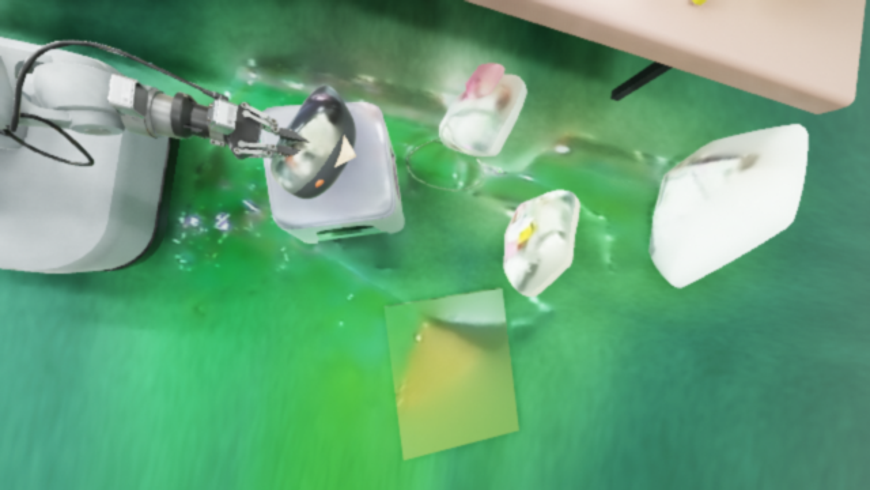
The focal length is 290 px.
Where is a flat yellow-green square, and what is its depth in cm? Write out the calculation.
Position in the image: (443, 398)
Opposite edges: (443, 296), (461, 444)
Size in pixels = sqrt((461 - 443)^2 + (444 - 296)^2) = 149 px
Physical size ≈ 60.6 cm
Depth = focal length * physical size / size in pixels = 290 * 60.6 / 149 = 117.9 cm
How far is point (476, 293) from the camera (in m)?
1.184
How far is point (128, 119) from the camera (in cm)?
41.9
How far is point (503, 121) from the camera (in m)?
1.043
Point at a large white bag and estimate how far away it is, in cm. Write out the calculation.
Position in the image: (695, 236)
Opposite edges: (701, 147), (758, 246)
Size in pixels = sqrt((758 - 701)^2 + (246 - 147)^2) = 114 px
Physical size ≈ 45.5 cm
Depth = focal length * physical size / size in pixels = 290 * 45.5 / 114 = 115.7 cm
